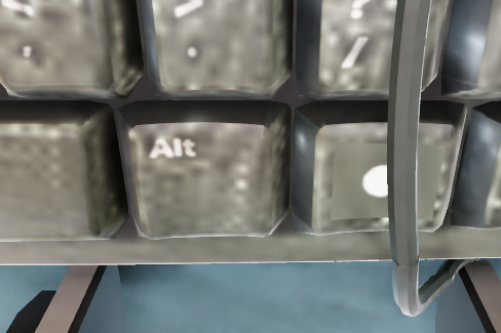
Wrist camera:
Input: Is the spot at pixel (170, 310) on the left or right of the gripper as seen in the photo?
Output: left
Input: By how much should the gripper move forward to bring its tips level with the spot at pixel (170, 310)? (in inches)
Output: approximately 0.3in
